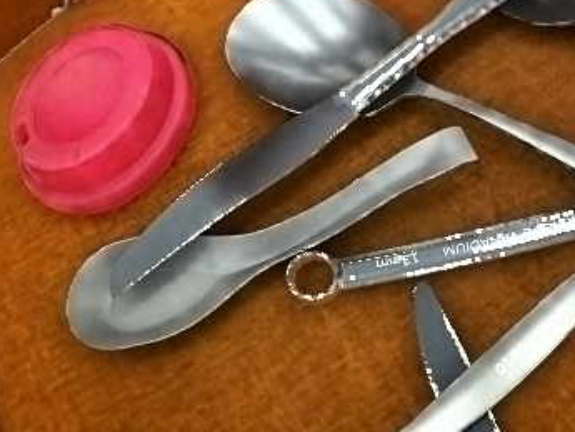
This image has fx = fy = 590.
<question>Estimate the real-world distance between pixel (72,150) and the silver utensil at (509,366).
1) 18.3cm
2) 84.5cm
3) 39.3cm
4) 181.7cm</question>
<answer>1</answer>
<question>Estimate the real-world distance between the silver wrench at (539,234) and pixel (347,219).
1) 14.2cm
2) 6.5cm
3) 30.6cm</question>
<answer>2</answer>
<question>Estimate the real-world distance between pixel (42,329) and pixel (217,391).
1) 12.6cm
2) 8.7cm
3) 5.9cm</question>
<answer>2</answer>
